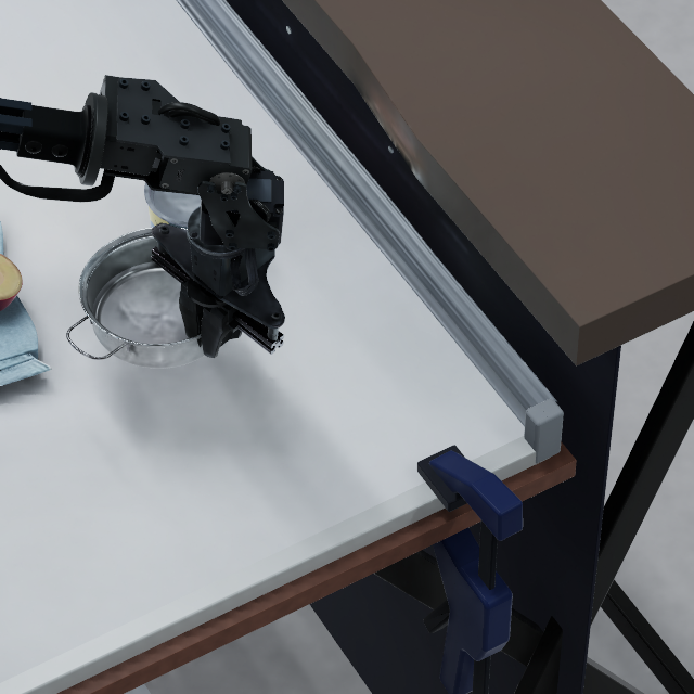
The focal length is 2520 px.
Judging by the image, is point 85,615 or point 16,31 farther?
point 16,31

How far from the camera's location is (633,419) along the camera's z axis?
250.8cm

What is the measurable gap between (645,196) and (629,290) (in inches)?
3.05

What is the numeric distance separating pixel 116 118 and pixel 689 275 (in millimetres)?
355

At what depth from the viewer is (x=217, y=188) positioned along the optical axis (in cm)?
138.7

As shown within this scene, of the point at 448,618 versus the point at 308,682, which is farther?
the point at 308,682

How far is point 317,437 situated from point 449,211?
0.530 feet

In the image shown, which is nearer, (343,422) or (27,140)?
(27,140)

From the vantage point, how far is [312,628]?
2.35 m

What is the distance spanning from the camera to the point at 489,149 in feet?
5.10

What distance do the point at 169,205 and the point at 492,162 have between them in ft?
0.71

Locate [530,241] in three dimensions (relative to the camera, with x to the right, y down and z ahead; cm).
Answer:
(10.9, -6.3, 150.2)

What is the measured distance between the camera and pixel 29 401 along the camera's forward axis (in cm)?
157.5

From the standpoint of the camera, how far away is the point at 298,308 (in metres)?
1.62

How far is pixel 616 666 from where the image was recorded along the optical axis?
7.601 ft

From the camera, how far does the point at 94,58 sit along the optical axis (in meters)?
1.78

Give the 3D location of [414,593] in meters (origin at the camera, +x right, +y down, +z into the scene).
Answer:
(0.044, 0.161, 1.649)

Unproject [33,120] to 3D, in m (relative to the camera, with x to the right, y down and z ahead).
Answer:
(-0.169, -0.122, 1.357)

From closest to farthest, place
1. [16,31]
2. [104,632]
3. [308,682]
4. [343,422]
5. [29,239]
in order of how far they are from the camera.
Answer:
[104,632]
[343,422]
[29,239]
[16,31]
[308,682]

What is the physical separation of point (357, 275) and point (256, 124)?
0.16 m

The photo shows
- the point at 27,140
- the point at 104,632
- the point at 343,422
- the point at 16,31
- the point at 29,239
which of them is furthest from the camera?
the point at 16,31

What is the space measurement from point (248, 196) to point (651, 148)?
283 mm

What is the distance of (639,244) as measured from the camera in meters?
1.50
